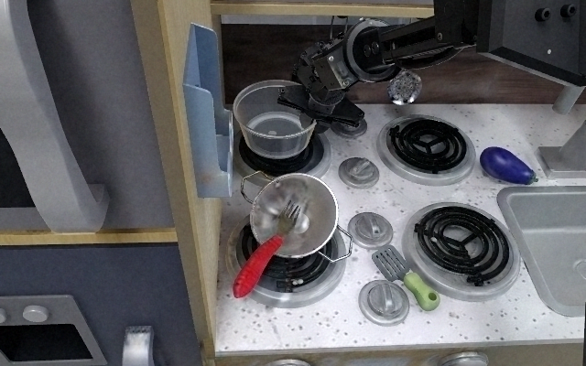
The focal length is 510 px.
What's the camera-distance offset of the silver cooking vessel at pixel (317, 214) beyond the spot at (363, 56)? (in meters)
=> 0.190 meters
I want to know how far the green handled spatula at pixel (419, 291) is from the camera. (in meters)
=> 0.531 meters
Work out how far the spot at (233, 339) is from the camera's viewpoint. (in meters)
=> 0.505 meters
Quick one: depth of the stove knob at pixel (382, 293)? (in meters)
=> 0.527 meters
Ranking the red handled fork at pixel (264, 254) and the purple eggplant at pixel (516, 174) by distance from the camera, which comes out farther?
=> the purple eggplant
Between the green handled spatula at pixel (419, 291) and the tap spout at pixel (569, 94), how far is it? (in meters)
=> 0.279 meters
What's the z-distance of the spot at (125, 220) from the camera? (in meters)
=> 0.363 meters
